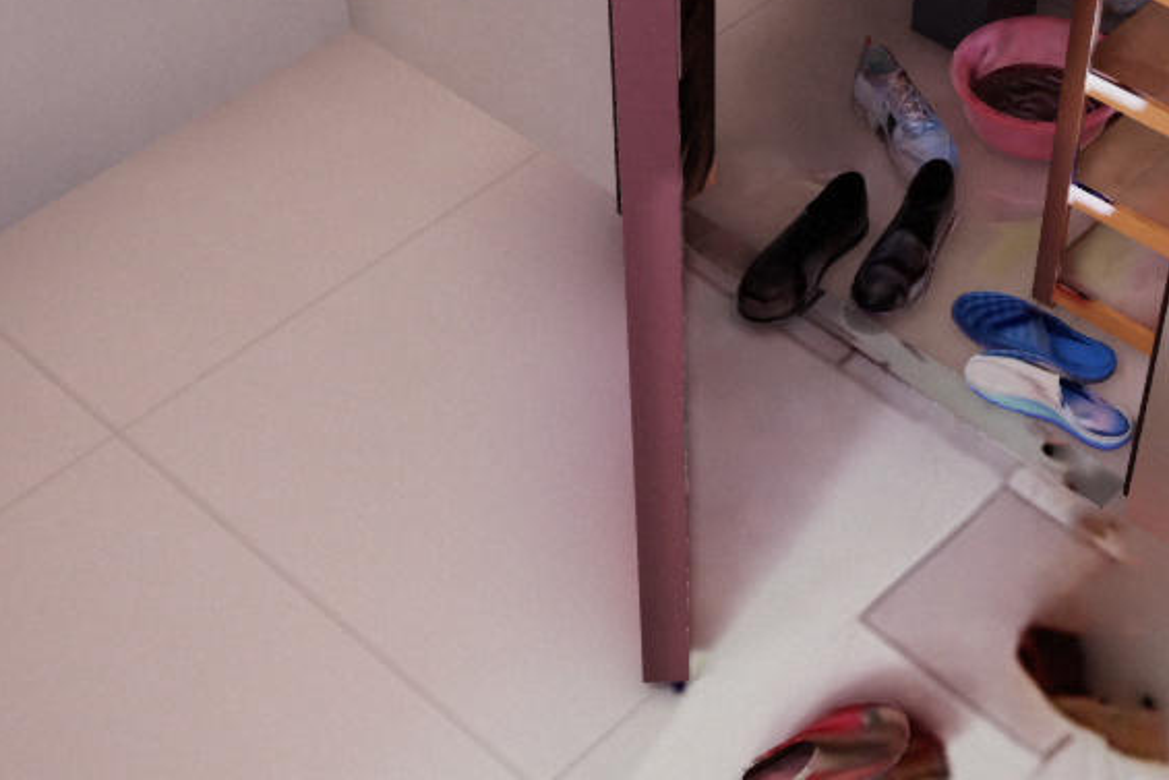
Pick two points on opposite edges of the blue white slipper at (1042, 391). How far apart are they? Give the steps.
True size ≈ 23.0 cm
Edge pixels: (970, 360), (1131, 430)
Size in pixels = √((1131 − 970)² + (430 − 360)²) = 176 px
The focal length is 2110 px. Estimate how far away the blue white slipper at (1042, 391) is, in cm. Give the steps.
Distance from the camera = focal length × true size / size in pixels = 2110 × 23.0 / 176 = 275.7 cm
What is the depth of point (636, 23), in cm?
179.4
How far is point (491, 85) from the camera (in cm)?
318.5
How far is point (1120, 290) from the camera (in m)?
2.896
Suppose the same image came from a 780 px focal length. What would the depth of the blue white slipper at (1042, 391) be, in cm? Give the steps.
Distance from the camera = focal length × true size / size in pixels = 780 × 23.0 / 176 = 101.9 cm
